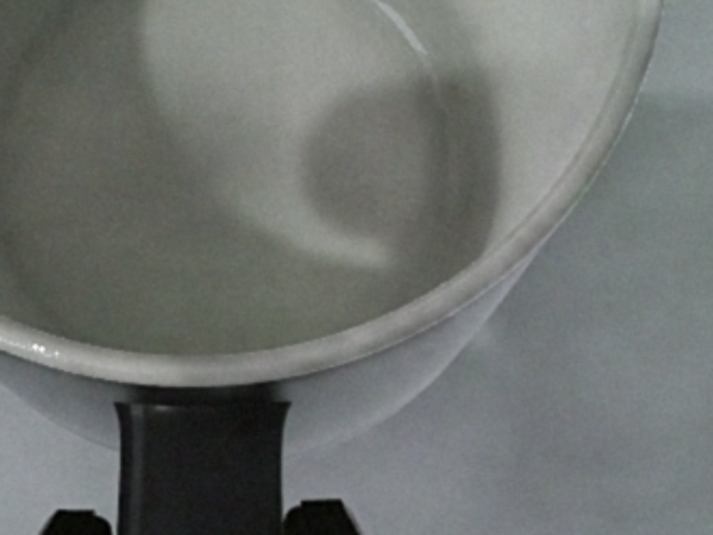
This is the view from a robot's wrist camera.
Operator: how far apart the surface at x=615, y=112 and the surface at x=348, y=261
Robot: 8.7 centimeters
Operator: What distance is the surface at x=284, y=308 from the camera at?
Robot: 17.6 centimeters
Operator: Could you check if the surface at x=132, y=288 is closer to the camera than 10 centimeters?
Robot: no
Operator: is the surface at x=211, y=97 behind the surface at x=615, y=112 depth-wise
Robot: yes
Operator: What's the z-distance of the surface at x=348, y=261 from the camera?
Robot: 17.9 centimeters
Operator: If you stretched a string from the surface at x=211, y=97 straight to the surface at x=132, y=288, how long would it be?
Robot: 3.4 centimeters
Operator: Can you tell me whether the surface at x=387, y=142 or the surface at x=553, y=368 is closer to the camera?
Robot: the surface at x=387, y=142
